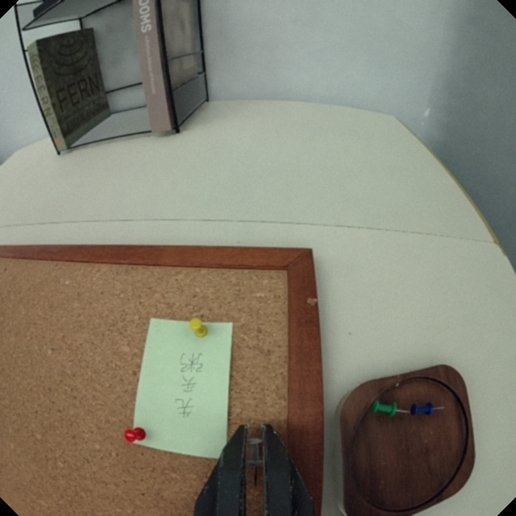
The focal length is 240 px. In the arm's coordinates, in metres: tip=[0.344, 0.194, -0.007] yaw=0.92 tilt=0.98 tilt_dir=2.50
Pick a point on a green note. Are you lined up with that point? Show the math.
Green note: pixel (173, 398)
Spot straight below the gripper: (255, 426)
Gap right in the picture ≈ -0.043 m
Gap up in the picture ≈ 0.012 m
Picture right, in the arm's axes = (cos(yaw), sin(yaw)) = (cos(0.92), sin(0.92)) = (0.606, 0.796)
Picture up, in the arm's axes = (-sin(yaw), cos(yaw)) = (-0.796, 0.606)
Move = gap right × picture right + gap up × picture up = -0.043 × (0.606, 0.796) + 0.012 × (-0.796, 0.606) = (-0.036, -0.027) m
Goal = tip + move = (0.344, 0.194) + (-0.036, -0.027) = (0.308, 0.167) m
Distance to move = √((-0.036)² + (-0.027)²) = 0.045 m
Lined up (within 0.02 m)? 0.045 ≥ 0.02, so no
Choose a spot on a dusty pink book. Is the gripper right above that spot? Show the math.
Dusty pink book: pixel (153, 64)
Spot straight below the gripper: (255, 426)
Gap right in the picture ≈ -0.149 m
Gap up in the picture ≈ 0.376 m
Picture right, in the arm's axes = (cos(yaw), sin(yaw)) = (cos(0.92), sin(0.92)) = (0.606, 0.796)
Picture up, in the arm's axes = (-sin(yaw), cos(yaw)) = (-0.796, 0.606)
Move = gap right × picture right + gap up × picture up = -0.149 × (0.606, 0.796) + 0.376 × (-0.796, 0.606) = (-0.390, 0.109) m
Goal = tip + move = (0.344, 0.194) + (-0.390, 0.109) = (-0.046, 0.303) m
Distance to move = √((-0.390)² + 0.109²) = 0.405 m
Lined up (within 0.02 m)? 0.405 ≥ 0.02, so no
